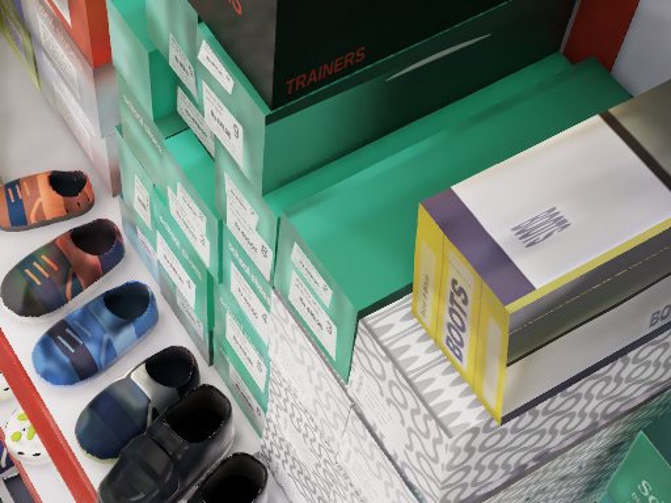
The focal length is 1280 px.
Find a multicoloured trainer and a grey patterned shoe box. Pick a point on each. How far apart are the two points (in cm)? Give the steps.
Multicoloured trainer: at (21, 290), depth ≈ 141.0 cm
Grey patterned shoe box: at (325, 380), depth ≈ 104.2 cm
Difference in the image plane ≈ 34.4 cm
Depth difference = 141.0 − 104.2 = 36.8 cm
Straight-line distance = √(difference in the image plane² + depth difference²) = √(34.4² + 36.8²) = 50.4 cm
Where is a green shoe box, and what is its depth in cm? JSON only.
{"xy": [195, 220], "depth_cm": 118.1}
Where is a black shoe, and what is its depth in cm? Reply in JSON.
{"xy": [188, 444], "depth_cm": 129.3}
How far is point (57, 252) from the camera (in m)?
1.416
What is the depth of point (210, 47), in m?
0.943
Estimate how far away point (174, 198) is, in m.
1.210
